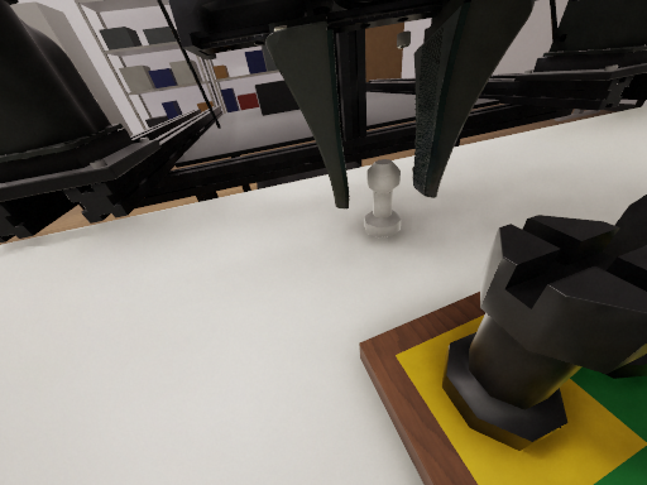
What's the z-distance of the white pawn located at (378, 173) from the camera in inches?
Around 4.5 inches
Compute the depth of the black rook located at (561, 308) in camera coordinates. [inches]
Around 1.1 inches
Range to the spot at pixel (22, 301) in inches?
Around 5.1 inches
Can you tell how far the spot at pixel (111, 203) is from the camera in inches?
Around 7.4 inches
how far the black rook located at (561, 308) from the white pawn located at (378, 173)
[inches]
Around 3.8 inches
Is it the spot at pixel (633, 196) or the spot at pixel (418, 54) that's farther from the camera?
The spot at pixel (633, 196)
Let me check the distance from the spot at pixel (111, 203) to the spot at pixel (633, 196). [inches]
Around 14.1 inches
